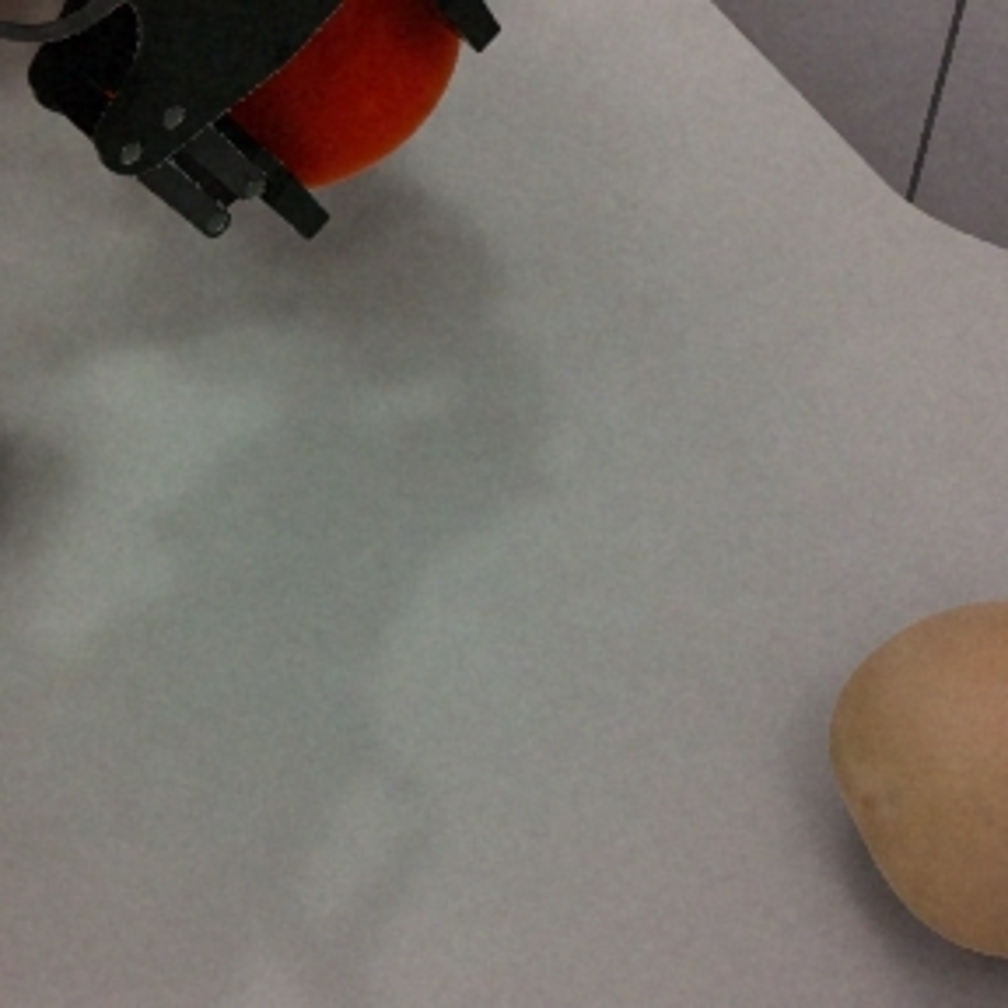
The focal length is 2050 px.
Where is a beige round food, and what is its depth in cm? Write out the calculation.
Location: (995, 820)
Endpoints: (992, 602), (992, 955)
Size in pixels = 955 - 602 = 353 px
Real size ~ 5.8 cm
Depth = focal length * real size / size in pixels = 2050 * 5.8 / 353 = 33.7 cm
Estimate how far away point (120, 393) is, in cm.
46.3
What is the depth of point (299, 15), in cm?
37.5
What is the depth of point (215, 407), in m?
0.46
